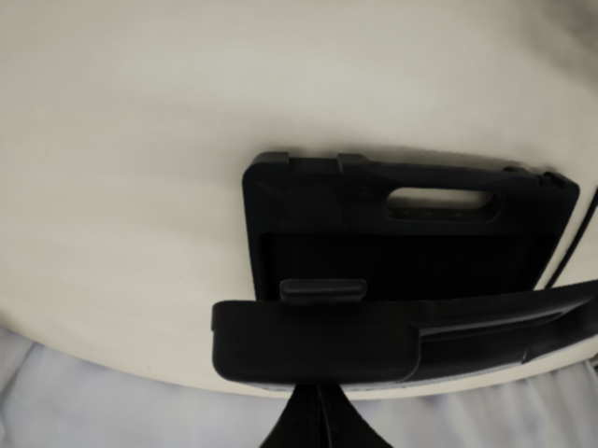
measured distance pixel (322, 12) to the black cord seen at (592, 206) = 31.8 centimeters
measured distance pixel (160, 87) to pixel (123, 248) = 15.5 centimeters
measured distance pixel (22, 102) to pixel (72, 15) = 9.3 centimeters
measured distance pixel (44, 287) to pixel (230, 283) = 27.6 centimeters
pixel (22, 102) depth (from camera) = 16.6 centimeters
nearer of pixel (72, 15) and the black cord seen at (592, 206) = pixel (72, 15)
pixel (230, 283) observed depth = 26.7 centimeters
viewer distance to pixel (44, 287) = 29.1 centimeters
